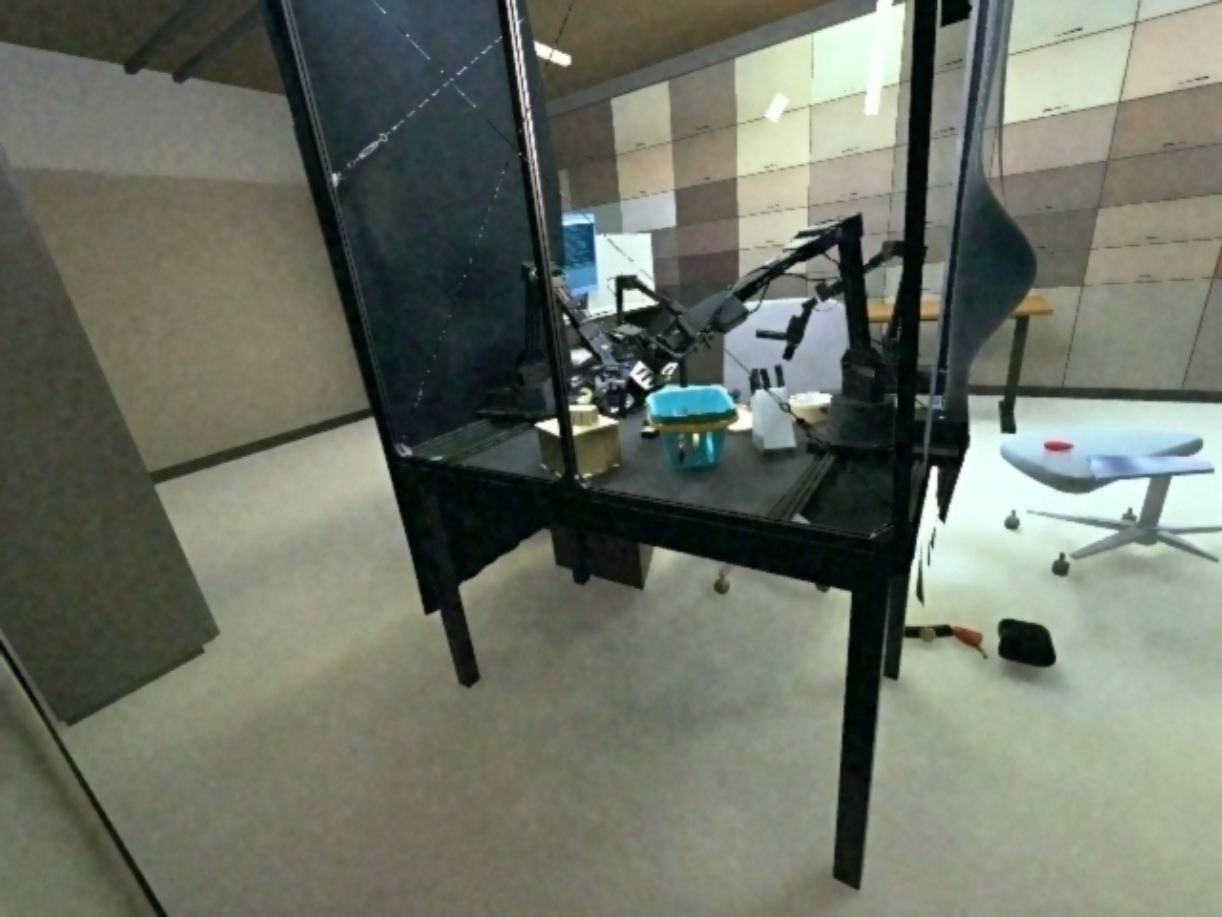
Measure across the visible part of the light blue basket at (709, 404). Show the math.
True size: about 15.5 cm
Edge pixels: (659, 429), (734, 423)
Size in pixels = sqrt((734 - 659)^2 + (429 - 423)^2) = 75 px
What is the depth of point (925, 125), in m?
0.56
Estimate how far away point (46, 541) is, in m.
1.54
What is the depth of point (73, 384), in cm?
155.4
